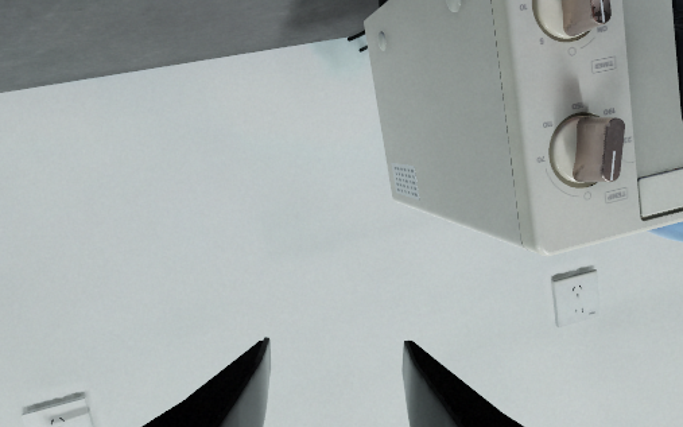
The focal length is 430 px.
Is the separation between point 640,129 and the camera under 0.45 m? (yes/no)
Yes

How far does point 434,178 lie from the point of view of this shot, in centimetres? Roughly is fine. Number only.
33

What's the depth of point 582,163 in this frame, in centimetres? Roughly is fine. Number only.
23

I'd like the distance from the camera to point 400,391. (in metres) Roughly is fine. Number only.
0.76

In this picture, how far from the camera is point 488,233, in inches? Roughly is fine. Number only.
11

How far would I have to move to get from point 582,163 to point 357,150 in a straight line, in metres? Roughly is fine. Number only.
0.45

